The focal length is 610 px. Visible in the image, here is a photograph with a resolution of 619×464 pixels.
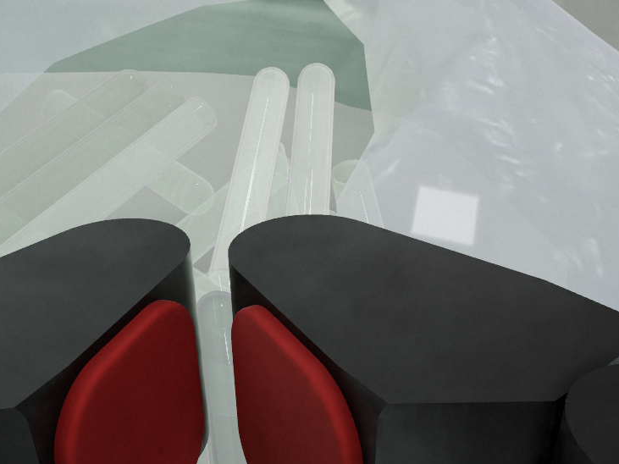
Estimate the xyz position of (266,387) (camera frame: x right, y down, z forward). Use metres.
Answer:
(-0.006, 0.021, 0.081)

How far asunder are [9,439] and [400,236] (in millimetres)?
61

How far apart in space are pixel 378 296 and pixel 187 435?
0.04m

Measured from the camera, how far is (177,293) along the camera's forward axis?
3.52 inches

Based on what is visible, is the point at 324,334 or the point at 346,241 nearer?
the point at 324,334

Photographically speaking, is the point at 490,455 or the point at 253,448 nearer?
the point at 490,455

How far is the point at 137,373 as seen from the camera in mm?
77

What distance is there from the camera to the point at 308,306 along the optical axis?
0.258ft

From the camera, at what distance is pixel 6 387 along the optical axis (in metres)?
0.06

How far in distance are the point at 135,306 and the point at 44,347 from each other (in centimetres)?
1.3

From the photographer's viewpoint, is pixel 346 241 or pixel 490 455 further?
pixel 346 241

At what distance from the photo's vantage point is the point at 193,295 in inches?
3.78

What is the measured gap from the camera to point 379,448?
0.213 feet

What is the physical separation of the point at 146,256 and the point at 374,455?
0.04m

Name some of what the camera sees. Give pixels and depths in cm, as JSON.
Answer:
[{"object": "clear test tube", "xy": [247, 199], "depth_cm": 15.4}]

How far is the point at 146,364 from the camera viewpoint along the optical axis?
0.08m

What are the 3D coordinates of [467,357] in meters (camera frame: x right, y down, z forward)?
(0.017, 0.014, 0.069)

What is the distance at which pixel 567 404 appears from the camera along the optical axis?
0.06 meters
